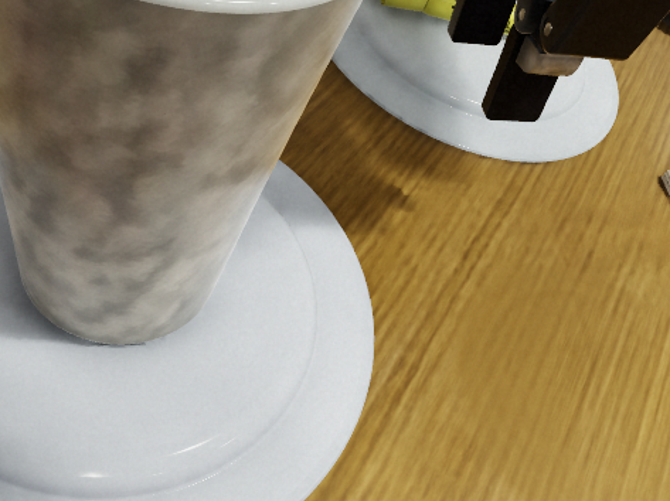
Between the point at (x=449, y=157) and the point at (x=211, y=154), which is nearer the lens?

point at (x=211, y=154)

Given the point at (x=230, y=104) and the point at (x=442, y=358), return the one farther from the camera.

point at (x=442, y=358)

Less than 800 mm from the camera: is that where the point at (x=486, y=184) is?

yes

Estimate the distance between the camera and the point at (x=211, y=221). (in mm)

188

How far apart are the point at (x=449, y=157) and the point at (x=211, y=154) in real space, point to point? (in mm)

212

Distance of the point at (x=638, y=13) from the lens? (in mm)

205

Find the distance between the point at (x=442, y=358) and the point at (x=638, y=13). (in mm)

142

